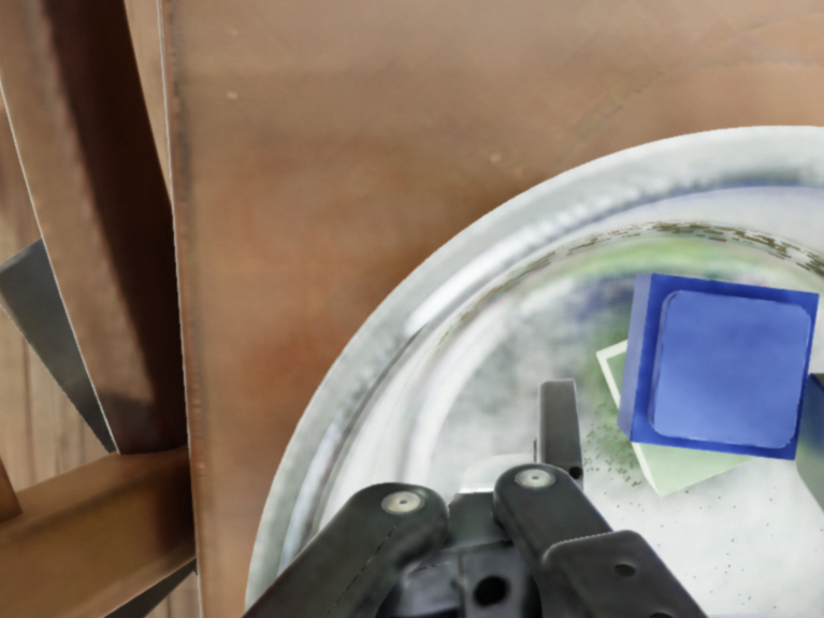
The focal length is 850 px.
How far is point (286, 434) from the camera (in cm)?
19.9
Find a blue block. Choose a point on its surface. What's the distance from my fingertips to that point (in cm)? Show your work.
Where the fingertips would meet: at (685, 414), depth ≈ 16.9 cm
Blue block: at (706, 345), depth ≈ 15.3 cm
Ahead = object depth - fingertip depth = 15.3 - 16.9 = -1.6 cm
Right of the fingertips ≈ 0.1 cm
Down from the fingertips ≈ -1.3 cm
Straight-line distance = √(ahead² + right² + down²) = √((-1.6)² + 0.1² + (-1.3)²) = 2.1 cm
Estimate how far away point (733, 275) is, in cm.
19.5
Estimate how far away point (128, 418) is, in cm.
23.5
